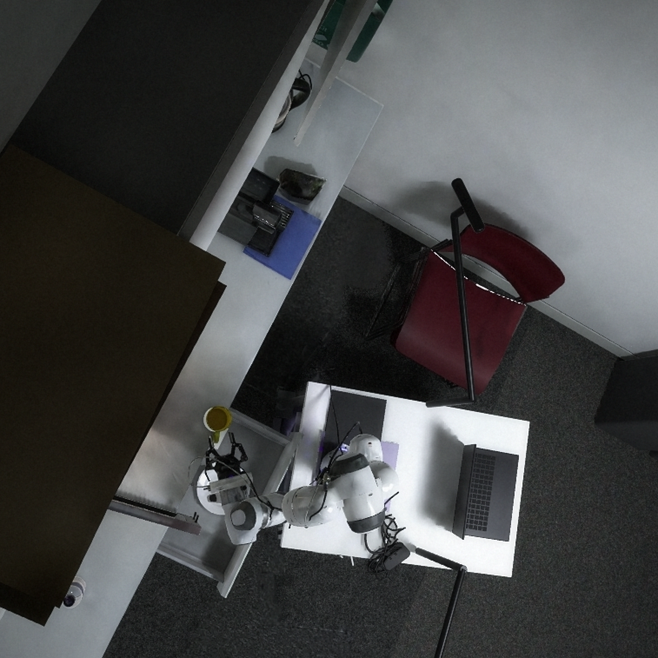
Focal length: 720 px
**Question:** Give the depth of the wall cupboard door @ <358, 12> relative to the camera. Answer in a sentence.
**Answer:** From the look of it, the wall cupboard door @ <358, 12> is 4.5 feet from the camera.

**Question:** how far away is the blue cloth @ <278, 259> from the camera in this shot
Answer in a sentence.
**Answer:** Relative to the camera, the blue cloth @ <278, 259> sits at a depth of 8.3 feet.

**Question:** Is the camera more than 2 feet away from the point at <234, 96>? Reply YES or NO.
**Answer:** YES

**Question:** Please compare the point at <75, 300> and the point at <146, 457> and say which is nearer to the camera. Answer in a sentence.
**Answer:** In the depth comparison of the point at <75, 300> and the point at <146, 457>, the closer one is the point at <75, 300>.

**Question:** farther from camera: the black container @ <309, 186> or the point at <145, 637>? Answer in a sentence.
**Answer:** Of the black container @ <309, 186> and the point at <145, 637>, the more remote from the camera is the point at <145, 637>.

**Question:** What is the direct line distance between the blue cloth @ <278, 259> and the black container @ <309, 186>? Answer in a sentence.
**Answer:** Measured in 3D, the distance from the blue cloth @ <278, 259> to the black container @ <309, 186> is 0.9 feet.

